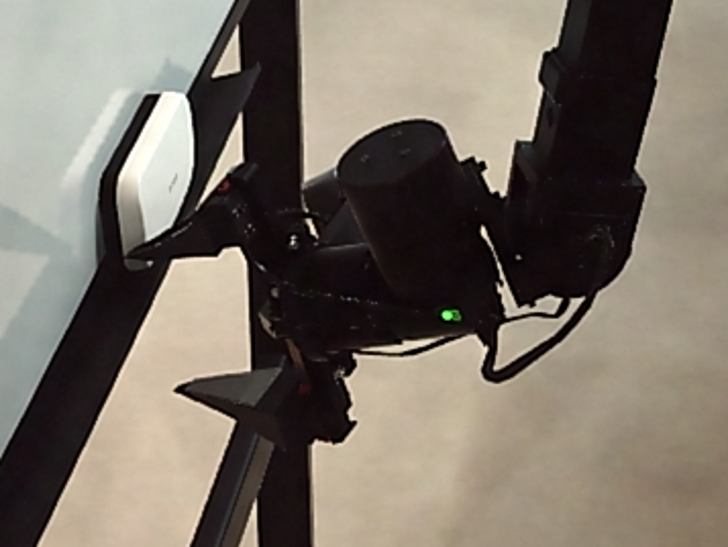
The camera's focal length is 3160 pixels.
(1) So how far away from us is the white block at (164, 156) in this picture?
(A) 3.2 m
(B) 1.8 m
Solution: B
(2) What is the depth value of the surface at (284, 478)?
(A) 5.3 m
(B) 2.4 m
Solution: B
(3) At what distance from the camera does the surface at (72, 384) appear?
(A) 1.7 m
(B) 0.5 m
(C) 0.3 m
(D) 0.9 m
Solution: A
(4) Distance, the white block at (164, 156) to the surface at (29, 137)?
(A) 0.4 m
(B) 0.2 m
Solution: B
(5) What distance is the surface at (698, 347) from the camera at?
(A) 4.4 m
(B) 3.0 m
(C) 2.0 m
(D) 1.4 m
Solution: B
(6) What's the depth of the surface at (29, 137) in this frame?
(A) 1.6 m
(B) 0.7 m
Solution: A
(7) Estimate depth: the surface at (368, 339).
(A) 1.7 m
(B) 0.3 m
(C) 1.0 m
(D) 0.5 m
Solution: A
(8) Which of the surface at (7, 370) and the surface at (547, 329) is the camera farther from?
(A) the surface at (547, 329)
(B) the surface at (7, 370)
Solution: A
